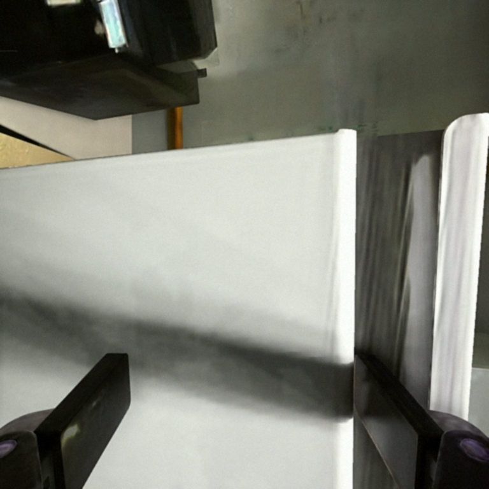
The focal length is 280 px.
fingertip distance (the spot at pixel (55, 188))	0.105m
fingertip distance (the spot at pixel (58, 298))	0.085m
fingertip distance (the spot at pixel (62, 228))	0.093m
